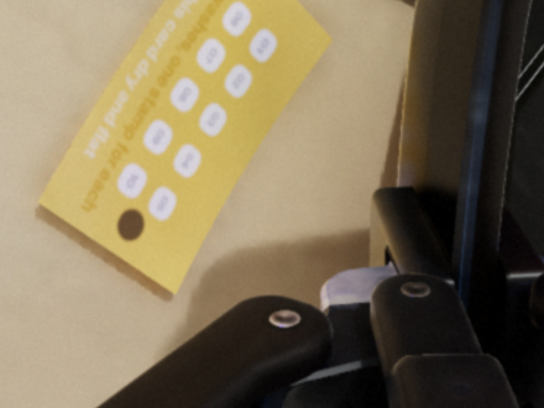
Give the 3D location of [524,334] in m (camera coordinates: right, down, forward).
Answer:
(0.035, 0.018, 0.134)

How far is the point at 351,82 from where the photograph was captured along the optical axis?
303mm

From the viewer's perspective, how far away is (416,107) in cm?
16.6

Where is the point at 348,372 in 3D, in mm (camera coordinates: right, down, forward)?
(10, 21, 121)

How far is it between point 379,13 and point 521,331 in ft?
0.608

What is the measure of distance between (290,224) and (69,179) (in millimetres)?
81

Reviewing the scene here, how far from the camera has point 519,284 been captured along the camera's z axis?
0.448ft

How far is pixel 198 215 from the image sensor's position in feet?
0.896

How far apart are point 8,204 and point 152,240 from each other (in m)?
0.043

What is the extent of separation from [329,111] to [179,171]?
0.192ft

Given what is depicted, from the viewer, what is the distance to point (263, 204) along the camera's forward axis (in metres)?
0.291

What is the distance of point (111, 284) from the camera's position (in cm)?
26.3

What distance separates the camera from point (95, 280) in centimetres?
26.0

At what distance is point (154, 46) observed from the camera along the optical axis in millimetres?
254

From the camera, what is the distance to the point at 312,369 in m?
0.118

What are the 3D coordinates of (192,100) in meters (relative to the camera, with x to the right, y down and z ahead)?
(-0.022, -0.029, 0.265)
